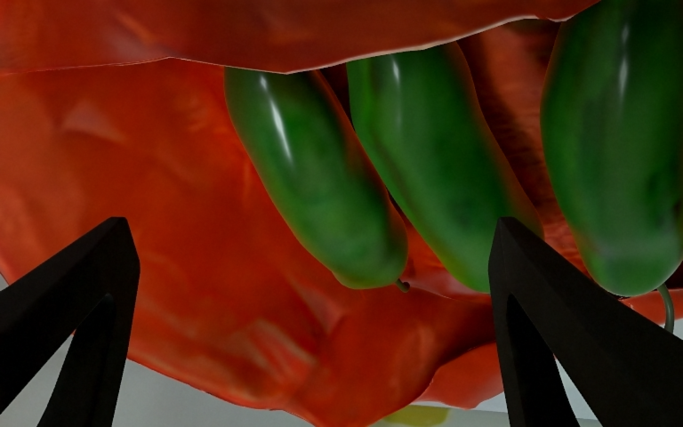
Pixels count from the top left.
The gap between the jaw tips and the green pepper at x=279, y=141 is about 6.1 centimeters.
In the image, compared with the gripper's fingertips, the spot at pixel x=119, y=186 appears higher.
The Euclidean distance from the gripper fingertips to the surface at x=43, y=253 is 9.8 centimeters.
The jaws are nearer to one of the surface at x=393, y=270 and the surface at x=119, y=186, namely the surface at x=119, y=186.
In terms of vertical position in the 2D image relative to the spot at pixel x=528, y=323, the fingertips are further up.
